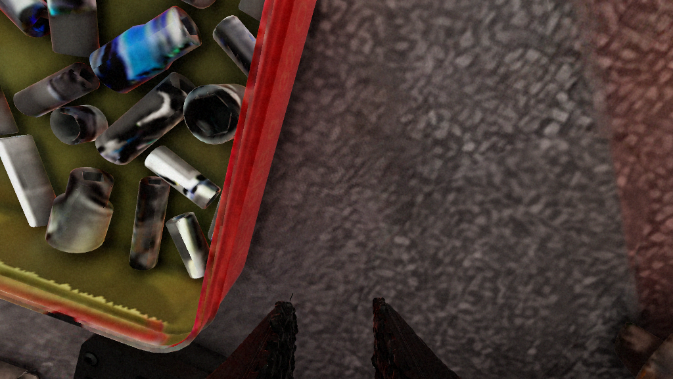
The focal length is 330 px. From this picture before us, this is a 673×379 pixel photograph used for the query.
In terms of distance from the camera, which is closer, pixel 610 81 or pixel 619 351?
pixel 610 81

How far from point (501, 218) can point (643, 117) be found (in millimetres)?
76

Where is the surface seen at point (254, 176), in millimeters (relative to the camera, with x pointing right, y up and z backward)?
(-36, 6, -145)

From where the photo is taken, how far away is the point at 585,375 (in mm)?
200

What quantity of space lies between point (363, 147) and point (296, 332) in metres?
0.101

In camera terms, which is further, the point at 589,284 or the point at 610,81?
the point at 589,284

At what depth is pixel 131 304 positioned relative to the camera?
0.566 feet

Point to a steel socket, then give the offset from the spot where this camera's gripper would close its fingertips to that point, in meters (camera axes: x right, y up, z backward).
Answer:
[119,145], offset (-0.106, 0.060, -0.065)

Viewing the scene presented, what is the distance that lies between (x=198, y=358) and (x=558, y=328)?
225 millimetres

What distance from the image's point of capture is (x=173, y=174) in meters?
0.169

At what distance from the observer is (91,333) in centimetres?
23.7

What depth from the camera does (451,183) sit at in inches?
6.78

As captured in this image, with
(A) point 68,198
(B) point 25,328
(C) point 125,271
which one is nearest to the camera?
(A) point 68,198

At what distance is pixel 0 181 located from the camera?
200mm

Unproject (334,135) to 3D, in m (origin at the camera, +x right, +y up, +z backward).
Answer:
(-0.001, 0.028, -0.171)

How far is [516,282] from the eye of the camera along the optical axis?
185 millimetres

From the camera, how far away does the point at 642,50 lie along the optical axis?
5.65 inches

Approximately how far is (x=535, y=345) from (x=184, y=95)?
0.239m
